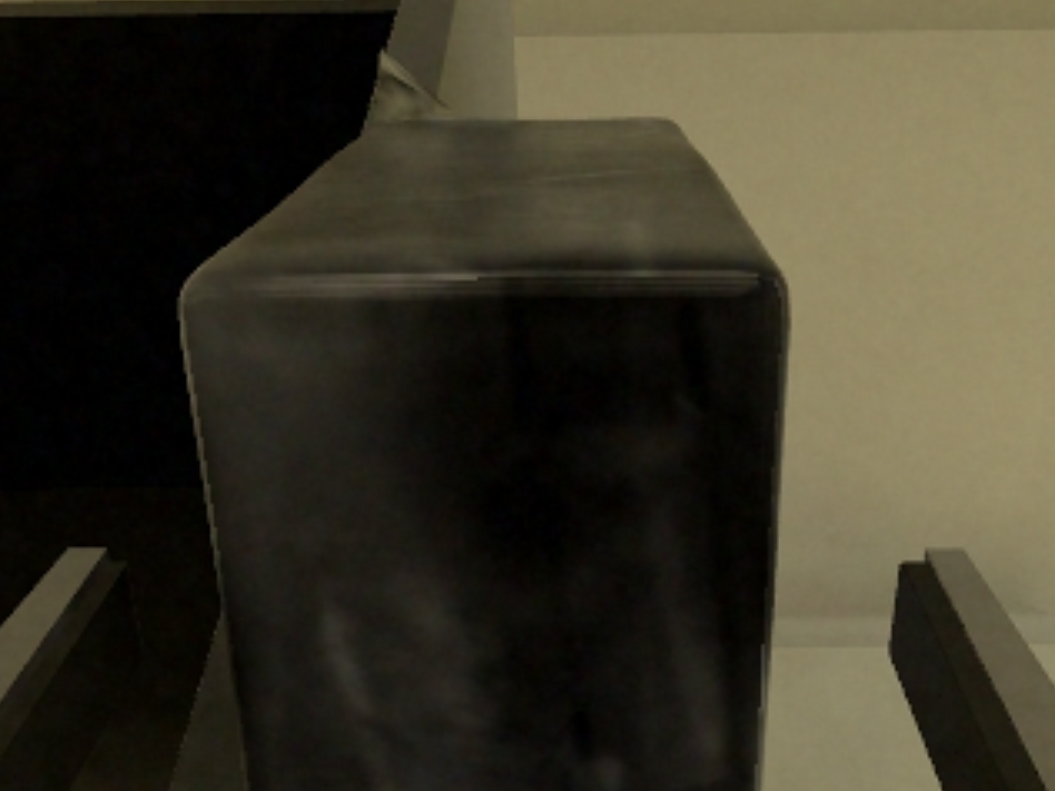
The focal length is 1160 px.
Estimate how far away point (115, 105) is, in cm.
56.8
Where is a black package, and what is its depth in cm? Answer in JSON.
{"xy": [398, 368], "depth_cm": 9.3}
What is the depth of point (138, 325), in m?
0.65
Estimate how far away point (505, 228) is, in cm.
10.4
